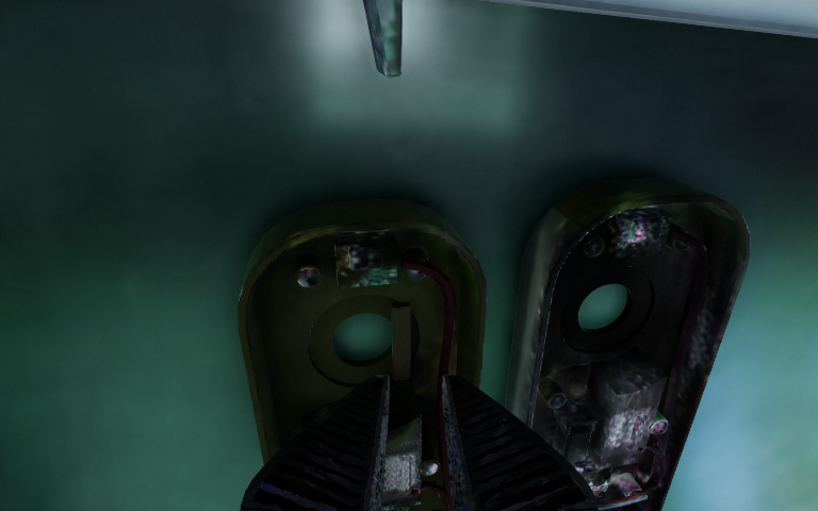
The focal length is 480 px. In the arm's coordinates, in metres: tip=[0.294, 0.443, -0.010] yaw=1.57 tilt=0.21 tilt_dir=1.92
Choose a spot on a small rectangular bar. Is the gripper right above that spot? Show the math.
Small rectangular bar: at (398, 334)
Spot straight below the gripper: (405, 349)
Error right in the image ≈ -0.002 m
Error up in the image ≈ 0.007 m
Image right, in the arm's axes = (cos(yaw), sin(yaw)) = (cos(1.57), sin(1.57)) = (0.001, 1.000)
Image up, in the arm's axes = (-sin(yaw), cos(yaw)) = (-1.000, 0.001)
Move = error right · image right + error up · image up = -0.002 · (0.001, 1.000) + 0.007 · (-1.000, 0.001) = (-0.007, -0.002) m
Goal = tip + move = (0.294, 0.443) + (-0.007, -0.002) = (0.287, 0.441) m
Length of the move = √((-0.007)² + (-0.002)²) = 0.007 m
Lined up (within 0.02 m)? 0.007 < 0.02, so yes
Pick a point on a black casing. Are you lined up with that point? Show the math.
Black casing: at (697, 246)
Spot straight below the gripper: (405, 349)
Error right in the image ≈ 0.097 m
Error up in the image ≈ 0.033 m
Image right, in the arm's axes = (cos(yaw), sin(yaw)) = (cos(1.57), sin(1.57)) = (0.001, 1.000)
Image up, in the arm's axes = (-sin(yaw), cos(yaw)) = (-1.000, 0.001)
Move = error right · image right + error up · image up = 0.097 · (0.001, 1.000) + 0.033 · (-1.000, 0.001) = (-0.033, 0.097) m
Goal = tip + move = (0.294, 0.443) + (-0.033, 0.097) = (0.261, 0.540) m
Length of the move = √((-0.033)² + 0.097²) = 0.102 m
Lined up (within 0.02 m)? 0.102 ≥ 0.02, so no
